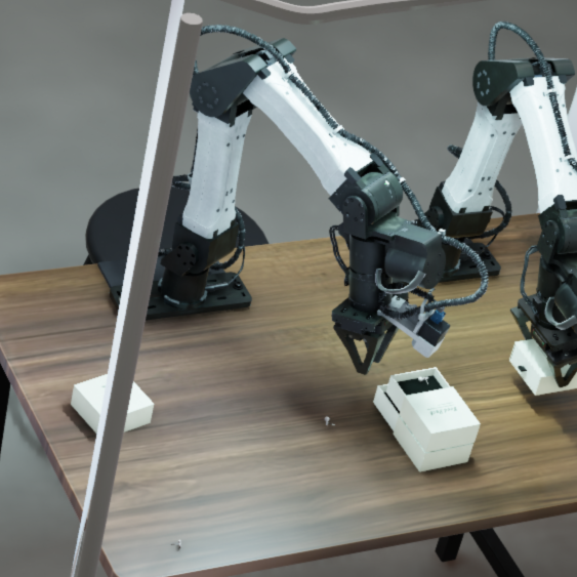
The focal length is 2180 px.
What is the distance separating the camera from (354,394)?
3.052 meters

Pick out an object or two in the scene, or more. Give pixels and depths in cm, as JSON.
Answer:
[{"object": "white box", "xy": [439, 428], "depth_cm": 291.9}]

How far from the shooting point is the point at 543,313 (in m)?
3.002

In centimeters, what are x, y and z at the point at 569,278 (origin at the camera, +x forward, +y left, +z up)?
(292.4, -37.6, 1.4)

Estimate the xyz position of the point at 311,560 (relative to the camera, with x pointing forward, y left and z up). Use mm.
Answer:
(2807, -29, -349)

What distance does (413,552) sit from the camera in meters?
3.899

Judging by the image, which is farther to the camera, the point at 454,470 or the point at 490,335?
the point at 490,335

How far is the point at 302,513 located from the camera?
2844mm

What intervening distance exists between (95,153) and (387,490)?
6.319 ft

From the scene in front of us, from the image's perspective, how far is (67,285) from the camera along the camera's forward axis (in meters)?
3.120

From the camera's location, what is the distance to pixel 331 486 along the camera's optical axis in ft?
9.501

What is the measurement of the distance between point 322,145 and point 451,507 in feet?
1.692

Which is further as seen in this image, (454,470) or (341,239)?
(341,239)

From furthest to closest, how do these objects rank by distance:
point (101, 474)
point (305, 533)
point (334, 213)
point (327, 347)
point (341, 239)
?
point (334, 213)
point (341, 239)
point (327, 347)
point (305, 533)
point (101, 474)

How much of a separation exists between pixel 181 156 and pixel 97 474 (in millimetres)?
2321

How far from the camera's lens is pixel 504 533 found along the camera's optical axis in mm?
3984

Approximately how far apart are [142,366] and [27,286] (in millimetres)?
221

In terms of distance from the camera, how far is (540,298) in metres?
2.992
